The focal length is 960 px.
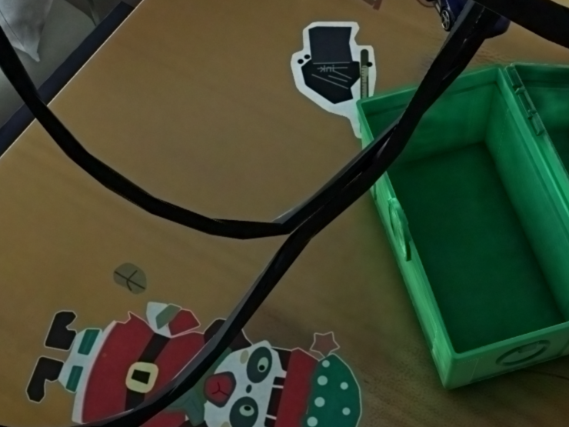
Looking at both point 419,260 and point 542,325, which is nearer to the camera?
point 419,260

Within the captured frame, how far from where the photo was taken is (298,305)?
1.603 ft

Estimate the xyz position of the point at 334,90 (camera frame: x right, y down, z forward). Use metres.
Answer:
(0.029, -0.071, 0.553)

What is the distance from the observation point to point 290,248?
0.290 meters

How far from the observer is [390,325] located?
480 millimetres

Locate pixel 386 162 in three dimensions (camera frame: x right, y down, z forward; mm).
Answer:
(30, -15, 284)

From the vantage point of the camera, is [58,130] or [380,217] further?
[380,217]

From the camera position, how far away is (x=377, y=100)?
47.6cm

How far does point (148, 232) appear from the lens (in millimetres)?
515

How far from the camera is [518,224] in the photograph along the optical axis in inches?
19.66

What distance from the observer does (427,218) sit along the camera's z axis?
19.88 inches

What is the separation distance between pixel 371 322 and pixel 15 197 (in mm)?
207

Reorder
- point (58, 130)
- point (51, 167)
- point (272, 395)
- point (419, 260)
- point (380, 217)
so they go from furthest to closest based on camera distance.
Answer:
point (51, 167) → point (380, 217) → point (272, 395) → point (419, 260) → point (58, 130)

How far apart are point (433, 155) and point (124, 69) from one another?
18.8 centimetres

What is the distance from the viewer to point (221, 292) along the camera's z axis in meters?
0.495

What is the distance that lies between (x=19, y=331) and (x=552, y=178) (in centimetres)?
27.3

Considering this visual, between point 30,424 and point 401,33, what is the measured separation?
0.300 m

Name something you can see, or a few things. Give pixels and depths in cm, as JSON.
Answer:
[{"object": "green treasure chest", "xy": [515, 261], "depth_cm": 48.9}]
